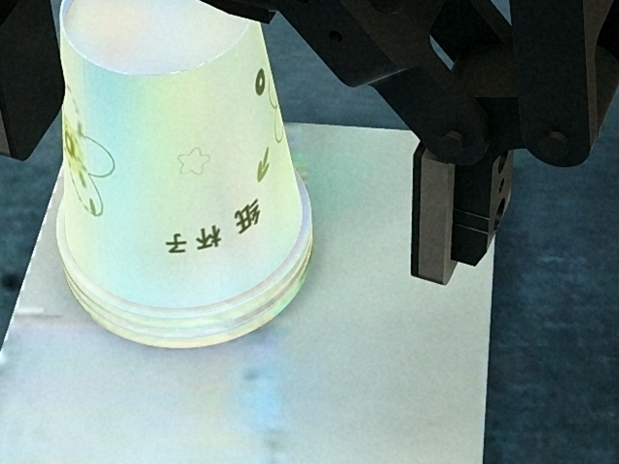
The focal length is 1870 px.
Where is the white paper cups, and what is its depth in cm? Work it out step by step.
Position in the image: (201, 114)
Endpoints: (63, 146), (288, 149)
Apparent size = sqrt((288 - 63)**2 + (149 - 146)**2) = 225 px
Actual size ~ 6.6 cm
Depth = focal length * actual size / apparent size = 1870 * 6.6 / 225 = 54.9 cm
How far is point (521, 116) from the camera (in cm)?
31.2
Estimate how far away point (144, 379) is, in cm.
55.7
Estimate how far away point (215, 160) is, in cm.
51.8
